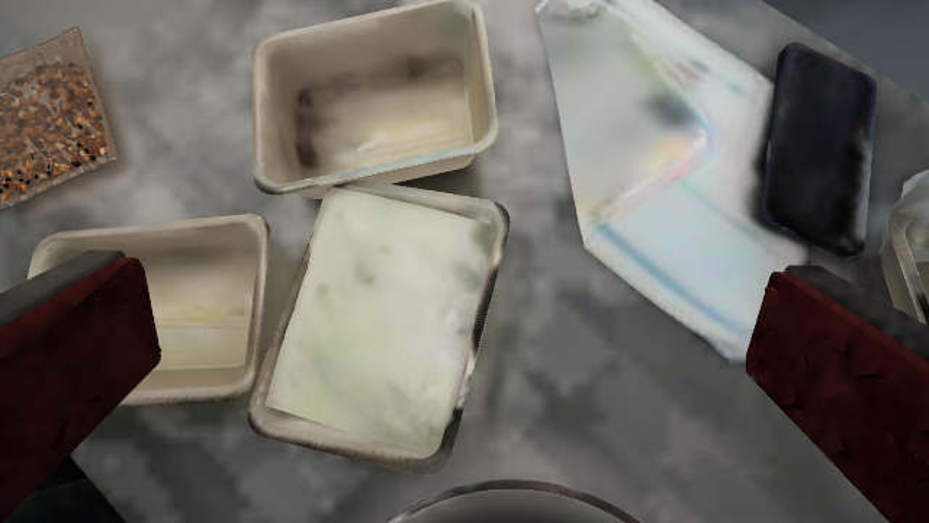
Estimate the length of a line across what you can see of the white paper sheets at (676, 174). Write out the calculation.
True size ≈ 14.9 cm
Edge pixels: (573, 196), (766, 155)
Size in the image = √((766 − 573)² + (196 − 155)²) = 197 px
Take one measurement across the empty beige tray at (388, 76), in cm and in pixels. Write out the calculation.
True size ≈ 17.4 cm
Edge pixels: (252, 125), (491, 74)
Size in the image = √((491 − 252)² + (125 − 74)²) = 244 px
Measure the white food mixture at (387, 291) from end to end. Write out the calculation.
True size ≈ 15.6 cm
Edge pixels: (349, 432), (411, 203)
Size in the image = √((411 − 349)² + (432 − 203)²) = 237 px
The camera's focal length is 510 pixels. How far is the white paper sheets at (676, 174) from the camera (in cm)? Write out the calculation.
Depth = focal length × true size / size in the image = 510 × 14.9 / 197 = 38.6 cm
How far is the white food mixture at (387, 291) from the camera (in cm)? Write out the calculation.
Depth = focal length × true size / size in the image = 510 × 15.6 / 237 = 33.6 cm
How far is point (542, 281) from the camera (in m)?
0.38
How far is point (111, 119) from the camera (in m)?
0.43
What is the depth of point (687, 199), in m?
0.38
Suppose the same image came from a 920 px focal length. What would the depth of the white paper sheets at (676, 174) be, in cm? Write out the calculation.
Depth = focal length × true size / size in the image = 920 × 14.9 / 197 = 69.6 cm
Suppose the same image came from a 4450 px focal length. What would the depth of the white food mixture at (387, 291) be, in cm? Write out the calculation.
Depth = focal length × true size / size in the image = 4450 × 15.6 / 237 = 292.9 cm
